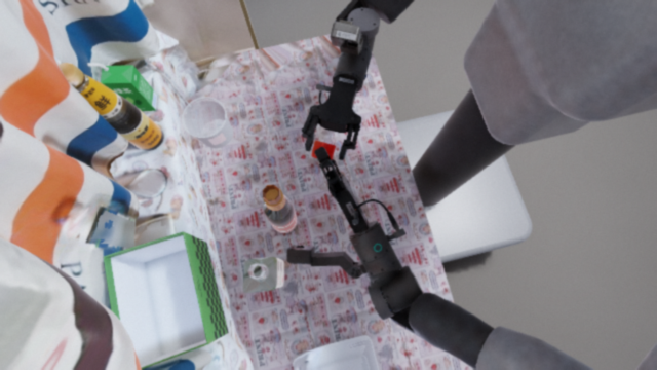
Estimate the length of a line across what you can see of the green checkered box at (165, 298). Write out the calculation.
Actual size: about 18.9 cm
Edges: (148, 242), (182, 354)
Size in the image = sqrt((182 - 148)^2 + (354 - 242)^2) = 117 px
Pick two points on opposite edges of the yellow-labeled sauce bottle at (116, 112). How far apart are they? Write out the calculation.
Actual size: about 5.1 cm
Edges: (108, 123), (128, 100)
Size in the image = sqrt((128 - 108)^2 + (123 - 100)^2) = 30 px
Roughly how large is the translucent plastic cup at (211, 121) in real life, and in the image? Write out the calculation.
Actual size: about 12.4 cm
Edges: (187, 105), (231, 135)
Size in the image = sqrt((231 - 187)^2 + (135 - 105)^2) = 53 px
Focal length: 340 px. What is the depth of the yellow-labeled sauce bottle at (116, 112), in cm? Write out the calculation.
Depth = focal length * actual size / size in the image = 340 * 5.1 / 30 = 57.8 cm
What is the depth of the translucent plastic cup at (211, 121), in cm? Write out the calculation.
Depth = focal length * actual size / size in the image = 340 * 12.4 / 53 = 79.5 cm
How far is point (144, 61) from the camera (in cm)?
77.2
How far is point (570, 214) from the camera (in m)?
1.321
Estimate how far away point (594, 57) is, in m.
0.291
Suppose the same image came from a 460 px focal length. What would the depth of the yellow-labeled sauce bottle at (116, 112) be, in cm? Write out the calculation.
Depth = focal length * actual size / size in the image = 460 * 5.1 / 30 = 78.2 cm
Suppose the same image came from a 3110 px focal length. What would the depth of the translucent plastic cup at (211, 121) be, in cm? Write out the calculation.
Depth = focal length * actual size / size in the image = 3110 * 12.4 / 53 = 727.6 cm
